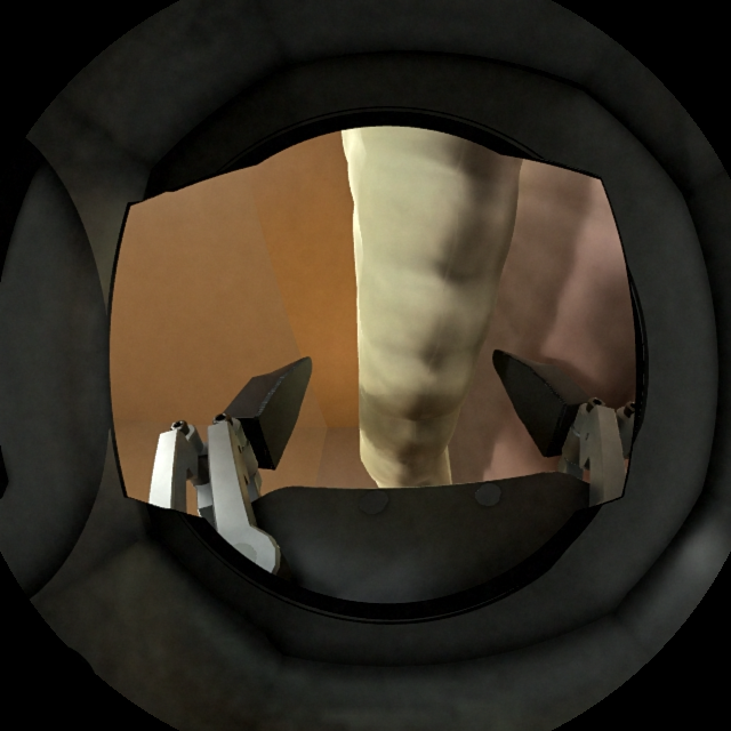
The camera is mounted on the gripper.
> Please identify which of the spot at pixel (394, 243) and the spot at pixel (395, 441) is nearest the camera.
spot at pixel (394, 243)
> I want to know how far the spot at pixel (514, 324) is from the camera. (Unit: meters) Just the number.
0.160
> Would you say the spot at pixel (378, 543) lies more than 0.02 meters from where the camera is?
Yes.
> Depth to the spot at pixel (474, 431), please. (Unit: meters) Just the number.
0.212
> Check: the spot at pixel (151, 428) nearer than 0.33 meters to camera?
No.
> How far away does the spot at pixel (344, 388) sit from the point where this was shot, in meters? Just the number.
0.406
> What is the direct line distance between the spot at pixel (151, 428) and the spot at pixel (344, 388), in meters? Just the number.
0.496
